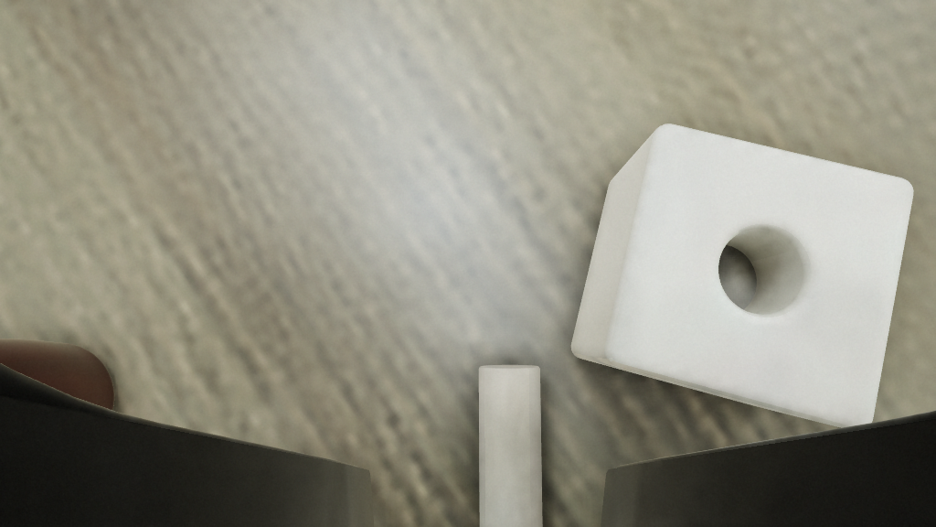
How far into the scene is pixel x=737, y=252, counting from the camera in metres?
0.089
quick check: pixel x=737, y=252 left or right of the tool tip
right
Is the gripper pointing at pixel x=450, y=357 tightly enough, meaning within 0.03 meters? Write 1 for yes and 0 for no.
1
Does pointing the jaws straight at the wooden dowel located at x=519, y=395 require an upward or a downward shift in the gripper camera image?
up
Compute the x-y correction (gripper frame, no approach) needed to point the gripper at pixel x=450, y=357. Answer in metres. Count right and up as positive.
-0.005, +0.010
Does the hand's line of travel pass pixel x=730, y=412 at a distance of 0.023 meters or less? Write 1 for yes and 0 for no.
0
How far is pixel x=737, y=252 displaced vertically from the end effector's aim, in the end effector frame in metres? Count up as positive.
+0.030
